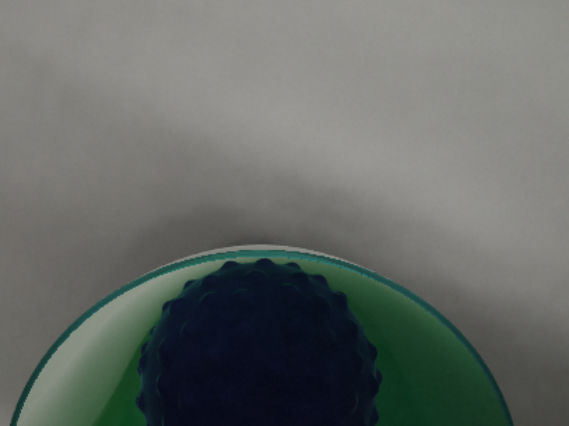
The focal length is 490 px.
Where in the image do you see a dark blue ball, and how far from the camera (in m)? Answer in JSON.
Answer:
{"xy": [206, 363], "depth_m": 0.137}

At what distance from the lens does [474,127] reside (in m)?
0.212

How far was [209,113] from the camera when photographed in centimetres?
20.4

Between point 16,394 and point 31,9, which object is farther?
point 16,394

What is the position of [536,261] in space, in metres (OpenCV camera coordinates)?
(0.111, 0.022, 0.223)

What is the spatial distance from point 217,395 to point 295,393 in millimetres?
22

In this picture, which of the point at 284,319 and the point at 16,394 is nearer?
the point at 284,319

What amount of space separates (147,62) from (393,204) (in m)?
0.120

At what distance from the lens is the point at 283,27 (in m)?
0.201

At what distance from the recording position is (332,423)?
13.8 centimetres

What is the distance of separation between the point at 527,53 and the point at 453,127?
0.042 m

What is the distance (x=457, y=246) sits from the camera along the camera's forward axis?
0.220 m

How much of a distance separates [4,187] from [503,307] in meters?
0.227

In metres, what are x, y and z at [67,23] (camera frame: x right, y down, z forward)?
(-0.088, -0.077, 0.195)

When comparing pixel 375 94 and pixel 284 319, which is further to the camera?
pixel 375 94

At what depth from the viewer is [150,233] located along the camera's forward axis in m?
0.210

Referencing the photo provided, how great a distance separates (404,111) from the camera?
209 mm

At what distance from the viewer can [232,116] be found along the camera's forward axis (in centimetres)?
20.5
